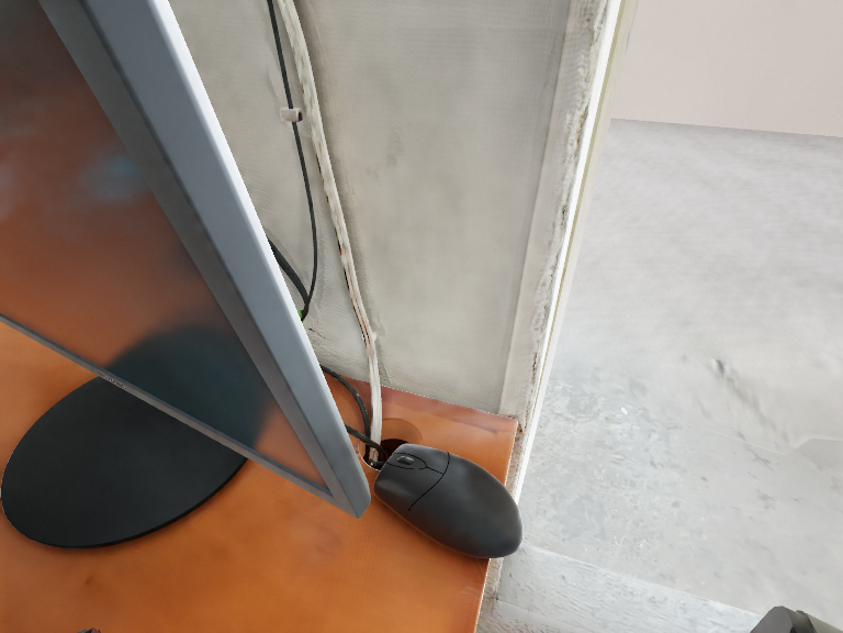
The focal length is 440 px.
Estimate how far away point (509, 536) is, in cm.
29.8
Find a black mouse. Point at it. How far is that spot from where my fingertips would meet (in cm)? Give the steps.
Where the fingertips would meet: at (422, 576), depth ≈ 10.1 cm
Black mouse: at (440, 478), depth ≈ 31.4 cm
Ahead = object depth − fingertip depth = 31.4 − 10.1 = 21.3 cm
Right of the fingertips ≈ 1.4 cm
Down from the fingertips ≈ 5.6 cm
Total distance = √(ahead² + right² + down²) = √(21.3² + 1.4² + 5.6²) = 22.1 cm
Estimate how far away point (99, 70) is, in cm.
8.5
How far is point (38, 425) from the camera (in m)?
0.384
